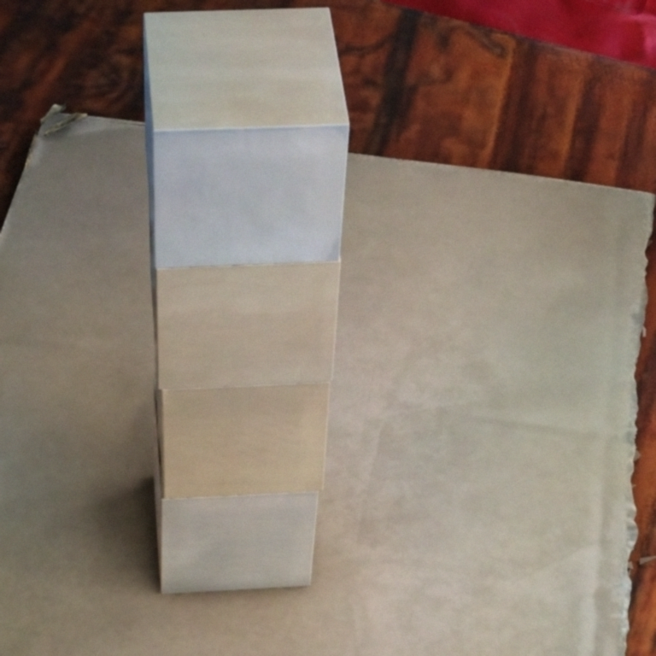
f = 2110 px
Prompt: Judging from the image, how far is point (289, 120) from the wooden block @ (272, 311)?
Response: ~3.2 inches

Prompt: Point (136, 635) farther than point (289, 120) by?
Response: 6.1 inches more distance.

Prompt: what depth is the wooden block @ (272, 311) at
Response: About 27.8 inches from the camera.

Prompt: how far point (486, 544) from point (247, 93)
Response: About 10.2 inches.

Prompt: Estimate the camera's range to point (477, 221).
Response: Roughly 37.9 inches from the viewpoint.

